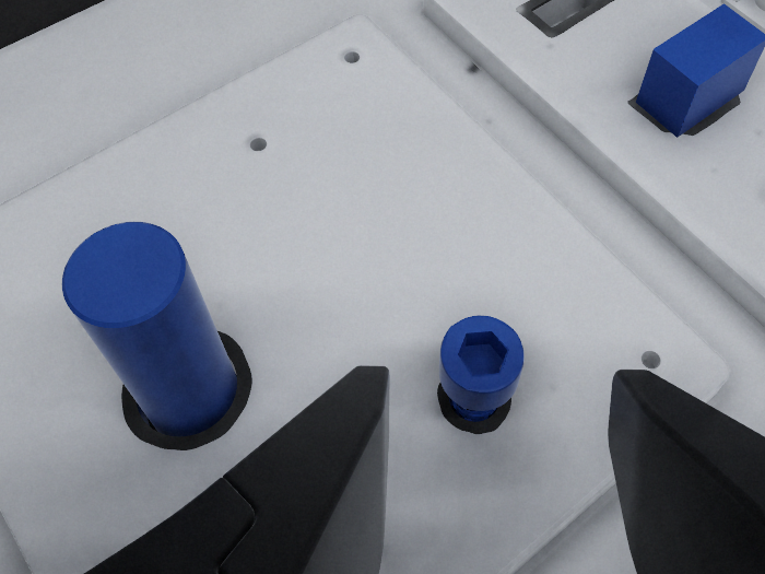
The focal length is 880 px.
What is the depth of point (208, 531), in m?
0.065
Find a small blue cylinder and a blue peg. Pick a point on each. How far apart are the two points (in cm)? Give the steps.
Small blue cylinder: at (490, 343), depth ≈ 14.0 cm
Blue peg: at (162, 355), depth ≈ 12.2 cm
Difference in the image plane ≈ 4.7 cm
Depth difference = 14.0 - 12.2 = 1.8 cm
Distance = √(difference in the image plane² + depth difference²) = √(4.7² + 1.8²) = 5.0 cm
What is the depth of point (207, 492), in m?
0.071
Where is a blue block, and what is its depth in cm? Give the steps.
Position in the image: (722, 63)
Opposite edges: (643, 108), (757, 28)
Apparent size = √((757 - 643)² + (108 - 28)²) = 139 px
True size ≈ 2.7 cm
Depth = focal length · true size / apparent size = 880 · 2.7 / 139 = 17.1 cm
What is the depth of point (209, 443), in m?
0.145
